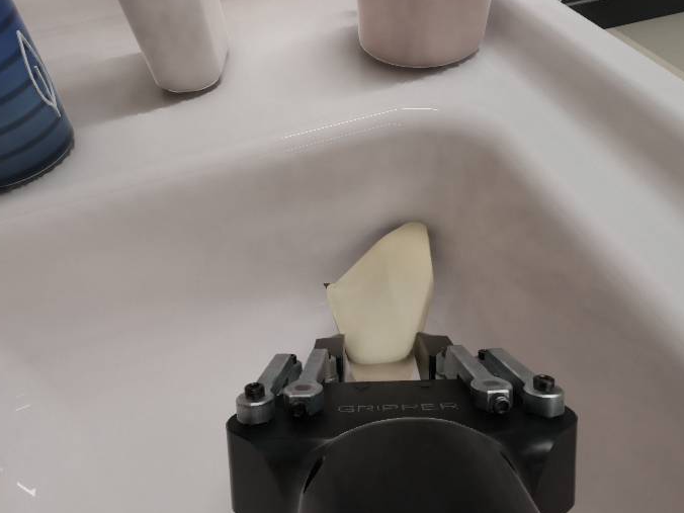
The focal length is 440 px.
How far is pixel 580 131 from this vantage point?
21.6 cm

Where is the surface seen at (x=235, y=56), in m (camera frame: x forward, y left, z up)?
(0.290, 0.069, 0.129)

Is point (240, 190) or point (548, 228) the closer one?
point (548, 228)

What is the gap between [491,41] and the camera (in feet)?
0.895

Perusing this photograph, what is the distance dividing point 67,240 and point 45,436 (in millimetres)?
134

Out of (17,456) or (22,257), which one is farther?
(17,456)

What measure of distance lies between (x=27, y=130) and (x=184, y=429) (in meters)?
0.187

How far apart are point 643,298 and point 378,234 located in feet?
0.501

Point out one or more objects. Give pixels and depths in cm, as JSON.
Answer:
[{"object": "white pump bottle", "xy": [164, 12], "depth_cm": 22.5}]

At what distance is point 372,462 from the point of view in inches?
3.04

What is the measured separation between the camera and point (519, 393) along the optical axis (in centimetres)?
12.5

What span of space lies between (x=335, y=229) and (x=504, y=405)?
17.2 cm

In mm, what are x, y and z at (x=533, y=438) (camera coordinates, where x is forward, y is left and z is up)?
(105, -46, -44)

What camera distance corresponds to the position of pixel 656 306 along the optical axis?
15.7 cm

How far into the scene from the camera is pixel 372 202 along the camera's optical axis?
0.874ft

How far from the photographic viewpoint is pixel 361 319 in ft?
0.734

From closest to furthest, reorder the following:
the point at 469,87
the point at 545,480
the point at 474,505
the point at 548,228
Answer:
the point at 474,505
the point at 545,480
the point at 548,228
the point at 469,87

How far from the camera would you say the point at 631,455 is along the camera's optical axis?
0.172 meters
